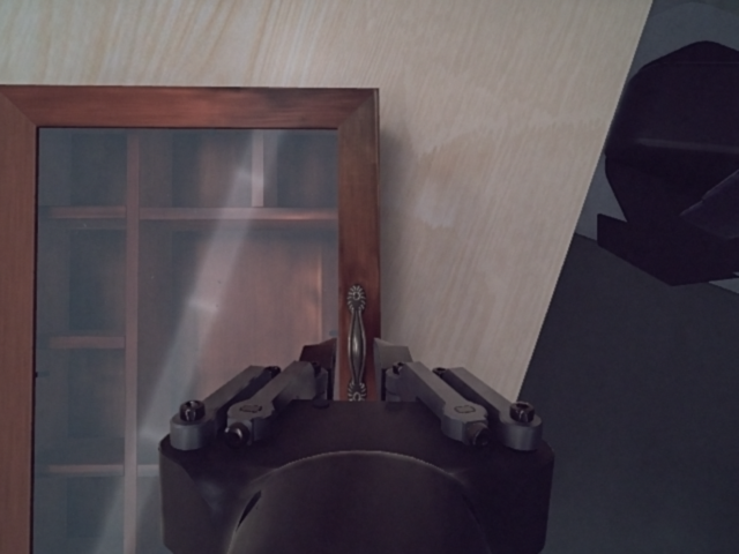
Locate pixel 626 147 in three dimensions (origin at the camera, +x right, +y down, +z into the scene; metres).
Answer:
(0.346, -0.175, 0.666)

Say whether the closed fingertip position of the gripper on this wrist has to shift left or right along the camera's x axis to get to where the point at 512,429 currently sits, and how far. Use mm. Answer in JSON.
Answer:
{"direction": "right", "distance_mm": 40}

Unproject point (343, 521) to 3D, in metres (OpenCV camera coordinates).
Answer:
(-0.004, 0.035, 0.070)

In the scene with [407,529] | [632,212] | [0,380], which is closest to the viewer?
[407,529]

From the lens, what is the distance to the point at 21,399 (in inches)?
9.52

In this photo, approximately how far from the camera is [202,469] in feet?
0.344

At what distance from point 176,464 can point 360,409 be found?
0.160 feet

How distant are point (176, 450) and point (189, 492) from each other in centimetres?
1.1

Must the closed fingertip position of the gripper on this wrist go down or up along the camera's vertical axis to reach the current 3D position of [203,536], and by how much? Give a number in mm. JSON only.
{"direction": "down", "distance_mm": 23}

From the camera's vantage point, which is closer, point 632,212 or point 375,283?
point 375,283

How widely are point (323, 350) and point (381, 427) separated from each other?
69 millimetres

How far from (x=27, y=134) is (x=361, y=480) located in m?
0.259

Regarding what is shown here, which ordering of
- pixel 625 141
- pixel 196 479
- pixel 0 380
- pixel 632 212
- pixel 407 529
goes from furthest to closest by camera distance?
pixel 632 212
pixel 625 141
pixel 0 380
pixel 196 479
pixel 407 529

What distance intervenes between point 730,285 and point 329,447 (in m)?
0.801

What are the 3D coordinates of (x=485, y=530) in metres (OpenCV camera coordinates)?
(0.023, 0.050, 0.097)

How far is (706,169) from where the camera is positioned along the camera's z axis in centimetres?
63.7

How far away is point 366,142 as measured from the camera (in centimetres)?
25.3

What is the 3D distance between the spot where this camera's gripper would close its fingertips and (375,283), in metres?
0.035

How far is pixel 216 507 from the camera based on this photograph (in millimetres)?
100

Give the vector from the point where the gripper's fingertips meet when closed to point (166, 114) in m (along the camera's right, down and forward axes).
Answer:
(-0.095, -0.113, 0.017)

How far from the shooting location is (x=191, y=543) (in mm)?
106

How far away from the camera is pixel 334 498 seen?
7.6 centimetres

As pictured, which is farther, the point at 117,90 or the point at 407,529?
the point at 117,90

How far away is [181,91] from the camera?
0.250m

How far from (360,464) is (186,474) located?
0.141ft

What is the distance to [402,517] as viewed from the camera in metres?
0.072
